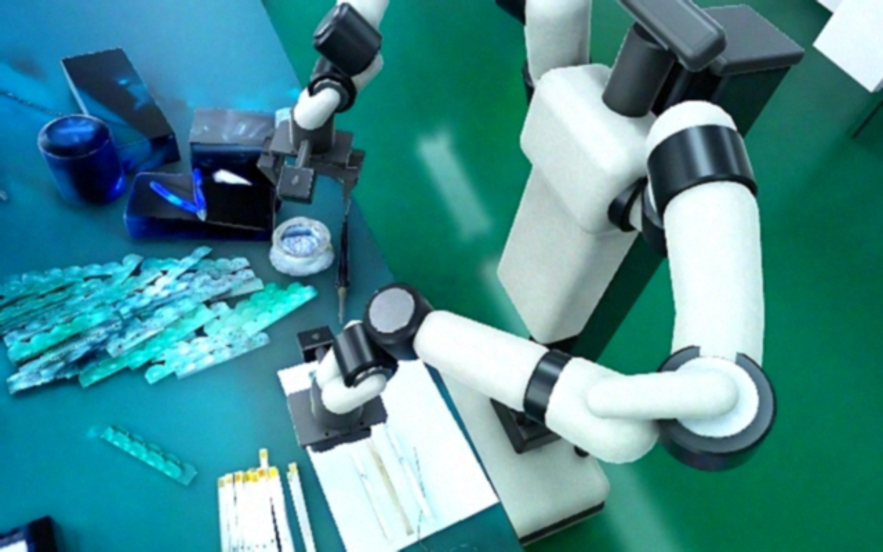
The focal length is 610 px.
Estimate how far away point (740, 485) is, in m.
1.70
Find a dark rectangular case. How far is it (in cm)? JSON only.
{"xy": [253, 209], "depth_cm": 101.9}
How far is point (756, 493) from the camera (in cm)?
168.8
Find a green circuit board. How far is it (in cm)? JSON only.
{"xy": [95, 342], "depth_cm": 83.4}
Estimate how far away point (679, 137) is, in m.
0.56
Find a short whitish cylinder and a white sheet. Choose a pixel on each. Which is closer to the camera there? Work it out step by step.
Short whitish cylinder: at (282, 262), depth ≈ 99.6 cm
White sheet: at (465, 493), depth ≈ 80.5 cm
Compare the depths: 80.5 < 99.6
Answer: white sheet
